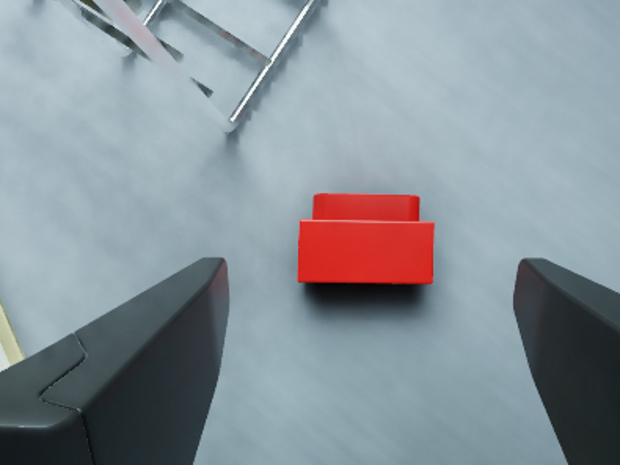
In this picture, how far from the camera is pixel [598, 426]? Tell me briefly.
7.8 centimeters, roughly.
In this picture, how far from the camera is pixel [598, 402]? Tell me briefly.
7.7 centimeters, roughly.
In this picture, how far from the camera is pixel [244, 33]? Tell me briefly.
16.1 centimeters, roughly.
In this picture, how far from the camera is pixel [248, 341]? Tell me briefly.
15.7 centimeters, roughly.
